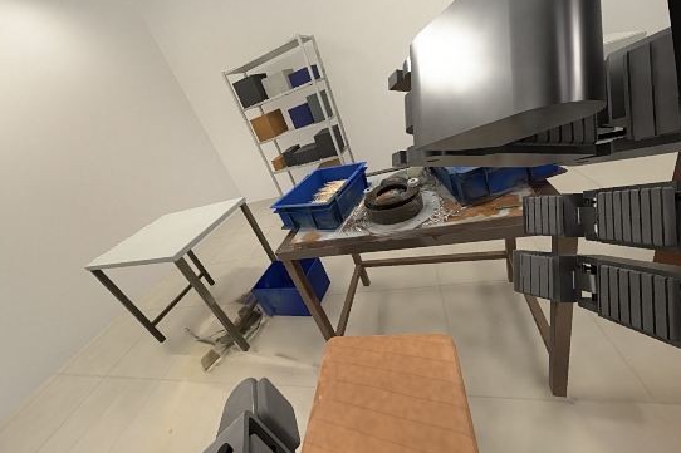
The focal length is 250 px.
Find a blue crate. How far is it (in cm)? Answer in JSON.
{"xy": [326, 215], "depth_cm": 95.6}
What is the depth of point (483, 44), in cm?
3.9
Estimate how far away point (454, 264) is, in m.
1.66
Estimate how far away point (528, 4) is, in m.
0.03
